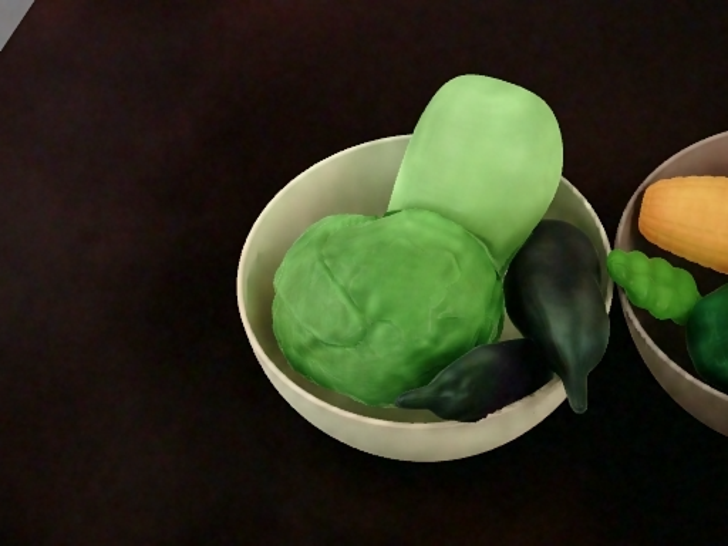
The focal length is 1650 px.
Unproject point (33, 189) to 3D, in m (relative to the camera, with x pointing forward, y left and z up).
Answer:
(0.884, 0.177, 0.045)

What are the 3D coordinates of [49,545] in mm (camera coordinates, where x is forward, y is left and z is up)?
(746, 142, -123)

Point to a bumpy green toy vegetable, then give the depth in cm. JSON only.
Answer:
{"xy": [680, 296], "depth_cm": 72.7}

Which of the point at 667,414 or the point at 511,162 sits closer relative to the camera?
the point at 511,162

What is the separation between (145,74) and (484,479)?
329 millimetres

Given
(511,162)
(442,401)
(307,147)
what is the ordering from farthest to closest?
(307,147), (511,162), (442,401)

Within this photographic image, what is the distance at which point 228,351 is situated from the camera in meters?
0.807

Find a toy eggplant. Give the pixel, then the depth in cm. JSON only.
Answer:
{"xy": [565, 255], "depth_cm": 72.1}

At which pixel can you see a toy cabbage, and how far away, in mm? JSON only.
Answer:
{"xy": [343, 310], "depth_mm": 689}

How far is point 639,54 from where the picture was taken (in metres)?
0.913

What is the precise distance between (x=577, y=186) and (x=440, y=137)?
0.503 ft

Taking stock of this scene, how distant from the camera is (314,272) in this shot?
706mm

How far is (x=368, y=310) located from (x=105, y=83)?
1.016 feet

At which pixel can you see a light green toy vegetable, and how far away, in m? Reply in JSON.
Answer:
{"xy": [514, 152], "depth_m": 0.715}

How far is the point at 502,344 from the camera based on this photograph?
0.686 m

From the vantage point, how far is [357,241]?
0.711 m

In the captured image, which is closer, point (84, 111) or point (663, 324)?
point (663, 324)

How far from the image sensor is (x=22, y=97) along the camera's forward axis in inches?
36.59

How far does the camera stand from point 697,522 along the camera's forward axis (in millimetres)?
727

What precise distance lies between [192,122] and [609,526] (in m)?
0.333

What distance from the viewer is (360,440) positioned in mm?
708
